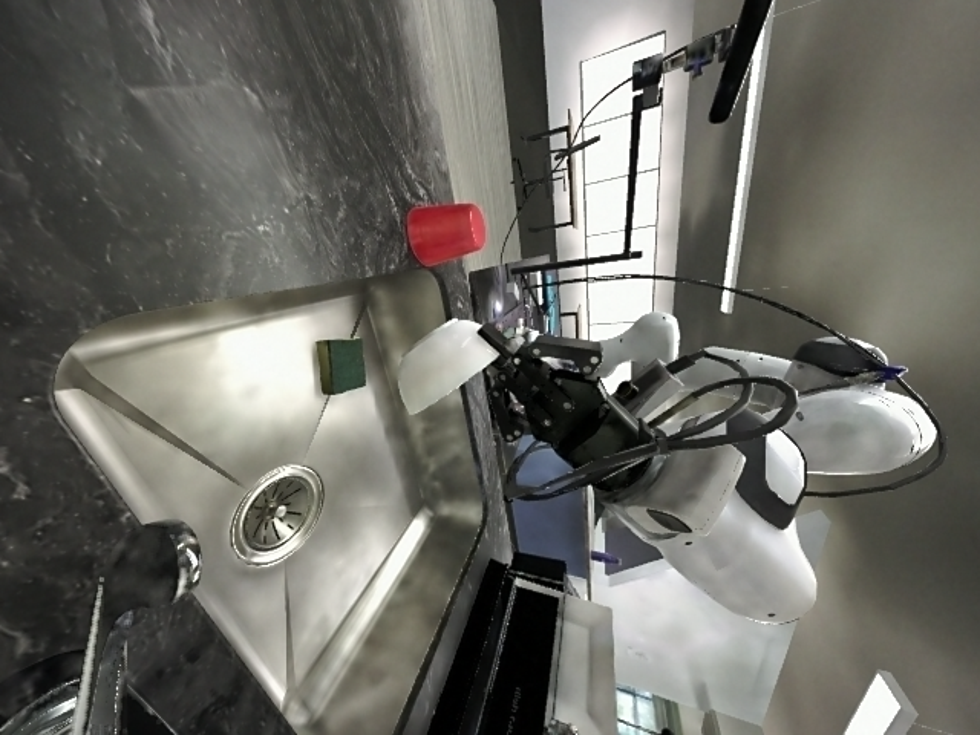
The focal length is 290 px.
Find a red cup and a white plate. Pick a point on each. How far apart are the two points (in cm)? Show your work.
Red cup: pixel (444, 228), depth ≈ 37.1 cm
White plate: pixel (578, 700), depth ≈ 43.6 cm
Gap across the image ≈ 69.4 cm
Depth gap = 43.6 - 37.1 = 6.5 cm
Distance = √(gap across the image² + depth gap²) = √(69.4² + 6.5²) = 69.7 cm
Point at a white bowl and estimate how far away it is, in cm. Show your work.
Pixel: (472, 354)
Opposite edges: (399, 389), (479, 336)
Apparent span = √((479 - 399)² + (389 - 336)²) = 96 px
Actual span ≈ 8.8 cm
Distance = focal length · actual span / apparent span = 290 · 8.8 / 96 = 26.6 cm
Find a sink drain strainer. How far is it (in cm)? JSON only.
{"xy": [264, 522], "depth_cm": 37.6}
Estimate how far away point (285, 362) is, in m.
0.376
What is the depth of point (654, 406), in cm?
30.3
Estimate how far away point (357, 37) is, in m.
0.309
